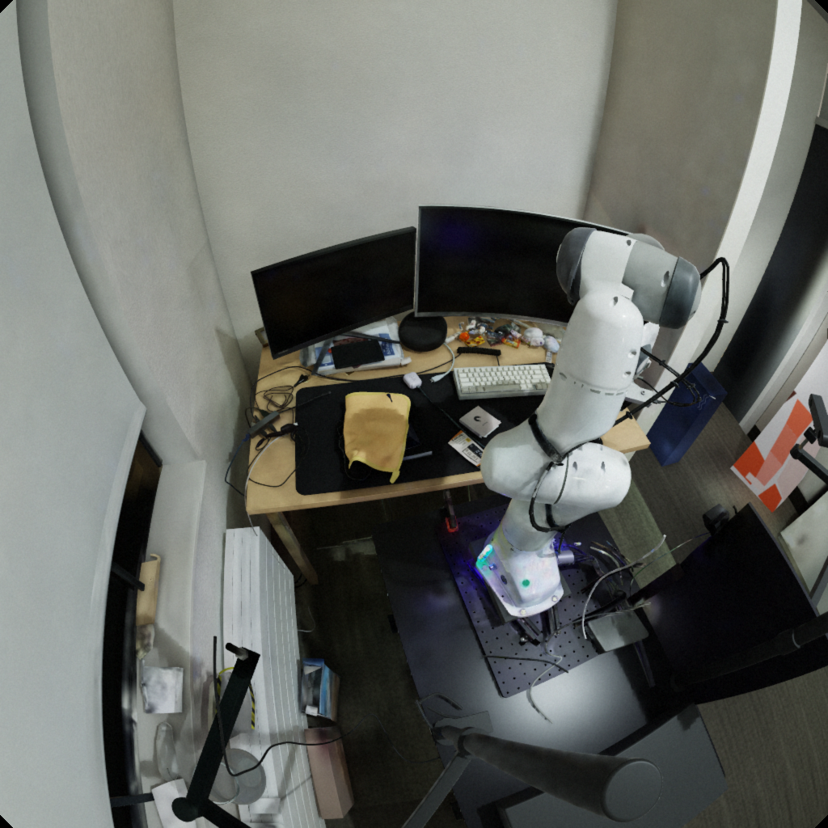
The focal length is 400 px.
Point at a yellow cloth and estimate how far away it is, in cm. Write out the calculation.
Pixel: (375, 420)
Opposite edges: (343, 434), (405, 439)
Apparent size = √((405 − 343)² + (439 − 434)²) = 62 px
Real size ≈ 17.3 cm
Distance = focal length × real size / apparent size = 400 × 17.3 / 62 = 111.6 cm
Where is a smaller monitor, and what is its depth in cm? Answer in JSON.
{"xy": [290, 293], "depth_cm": 105.9}
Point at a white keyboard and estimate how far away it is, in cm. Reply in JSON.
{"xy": [492, 382], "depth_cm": 123.8}
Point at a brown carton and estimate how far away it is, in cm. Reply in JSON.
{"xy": [324, 762], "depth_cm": 87.3}
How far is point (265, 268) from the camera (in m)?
0.968
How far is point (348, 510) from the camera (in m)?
1.792
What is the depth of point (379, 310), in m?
1.298
